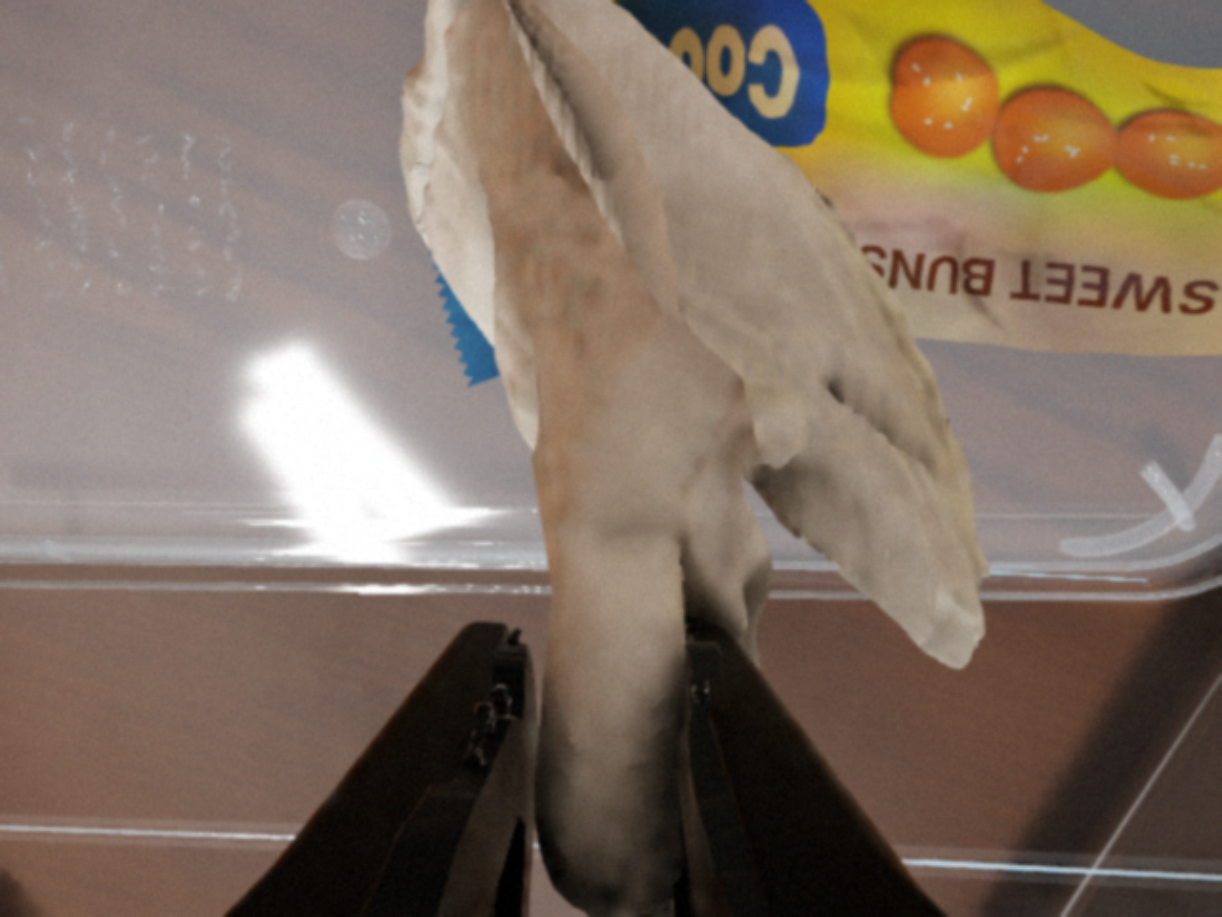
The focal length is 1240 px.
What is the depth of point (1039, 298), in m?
0.177
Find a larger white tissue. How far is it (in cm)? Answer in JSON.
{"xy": [650, 310], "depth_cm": 8.4}
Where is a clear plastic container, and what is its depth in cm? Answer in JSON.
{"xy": [306, 554], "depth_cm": 20.5}
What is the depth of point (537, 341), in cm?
9.6
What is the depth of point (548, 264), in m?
0.094
